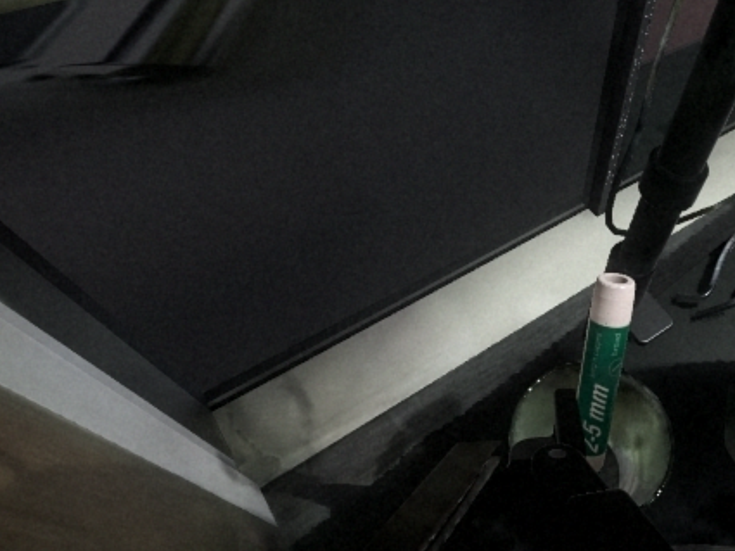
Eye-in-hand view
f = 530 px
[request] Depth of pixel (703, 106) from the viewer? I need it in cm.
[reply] 18.0
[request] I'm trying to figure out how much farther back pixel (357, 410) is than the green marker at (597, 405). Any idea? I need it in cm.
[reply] 105.1
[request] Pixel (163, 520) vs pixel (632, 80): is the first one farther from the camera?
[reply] no
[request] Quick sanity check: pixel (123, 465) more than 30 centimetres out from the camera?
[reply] yes
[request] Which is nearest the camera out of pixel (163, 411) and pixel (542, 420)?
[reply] pixel (542, 420)
